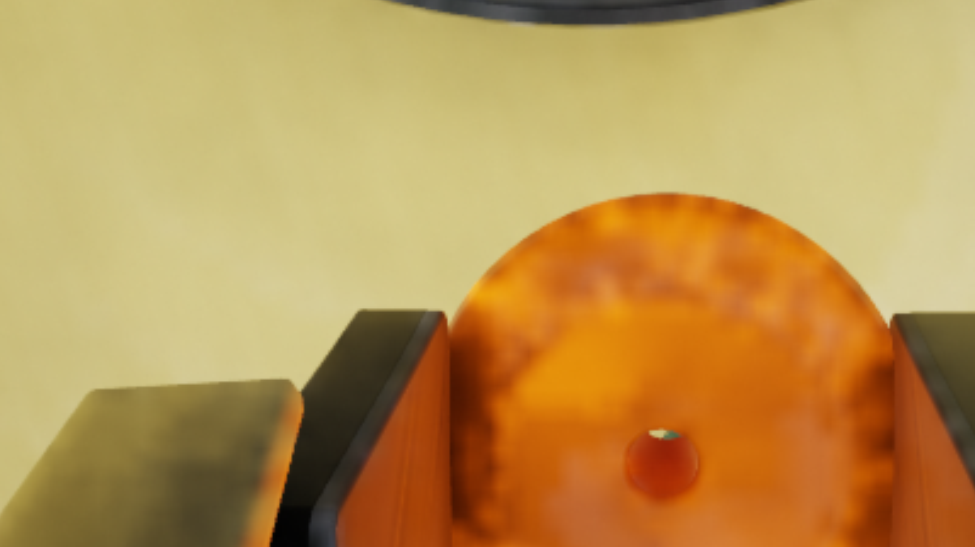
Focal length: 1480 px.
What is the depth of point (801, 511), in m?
0.11
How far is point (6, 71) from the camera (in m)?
0.22
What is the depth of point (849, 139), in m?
0.22
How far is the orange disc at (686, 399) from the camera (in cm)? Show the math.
True size ≈ 3.3 cm
Edge pixels: (449, 399), (894, 399)
Apparent size = 894 − 449 = 445 px
Depth = focal length × true size / apparent size = 1480 × 3.3 / 445 = 11.0 cm
